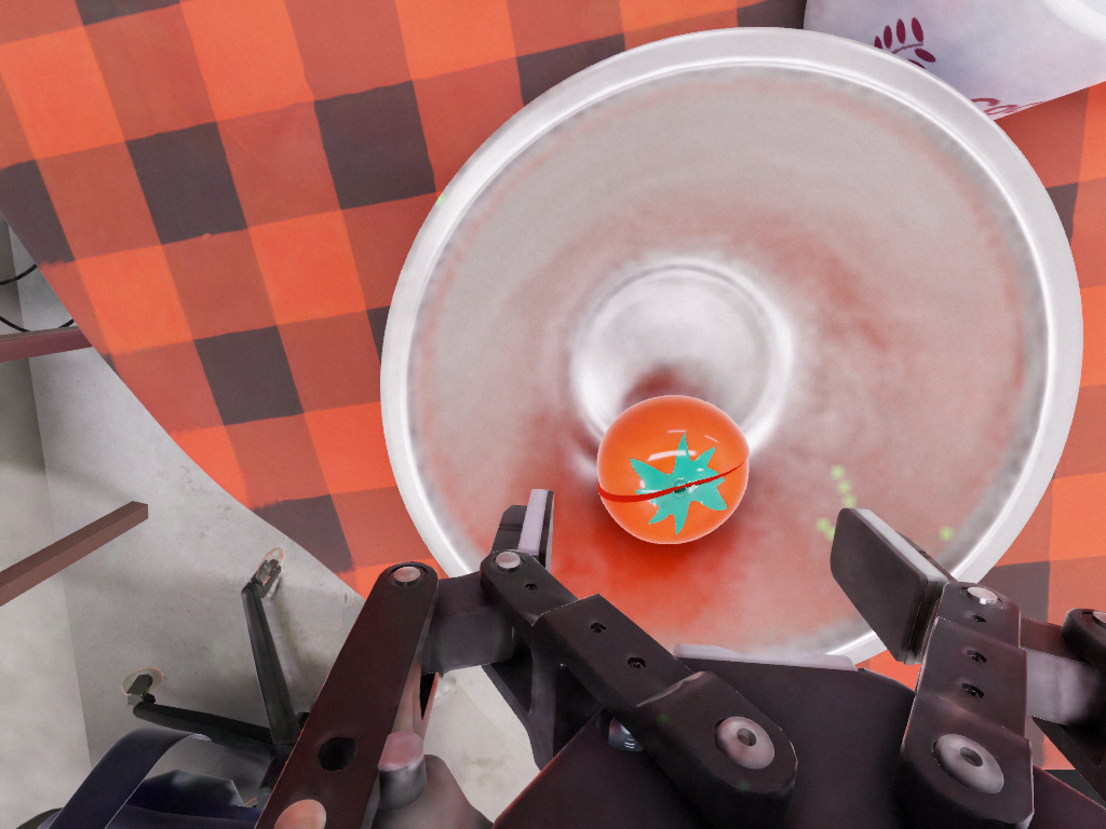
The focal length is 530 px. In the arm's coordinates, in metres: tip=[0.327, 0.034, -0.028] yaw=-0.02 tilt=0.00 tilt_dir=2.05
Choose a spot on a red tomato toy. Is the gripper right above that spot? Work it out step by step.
Red tomato toy: pixel (652, 460)
Spot straight below the gripper: (669, 477)
Error right in the image ~ -0.007 m
Error up in the image ~ 0.005 m
Image right, in the arm's axes = (cos(yaw), sin(yaw)) = (cos(-0.02), sin(-0.02)) = (1.000, -0.020)
Image up, in the arm's axes = (-sin(yaw), cos(yaw)) = (0.020, 1.000)
Move = error right * image right + error up * image up = -0.007 * (1.000, -0.020) + 0.005 * (0.020, 1.000) = (-0.007, 0.005) m
Goal = tip + move = (0.327, 0.034) + (-0.007, 0.005) = (0.320, 0.039) m
Length of the move = sqrt((-0.007)**2 + 0.005**2) = 0.009 m
Lined up (within 0.02 m)? 0.009 < 0.02, so yes
